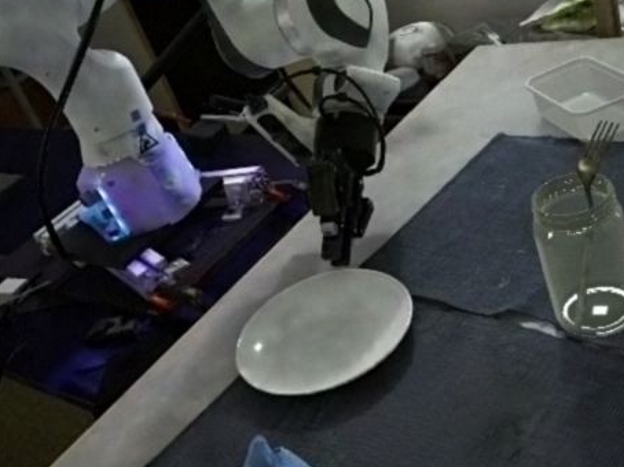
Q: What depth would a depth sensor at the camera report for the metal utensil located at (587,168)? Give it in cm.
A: Approximately 76.7 cm
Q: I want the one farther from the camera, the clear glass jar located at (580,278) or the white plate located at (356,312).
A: The white plate
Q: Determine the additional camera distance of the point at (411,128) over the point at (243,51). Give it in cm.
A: Approximately 26.7 cm
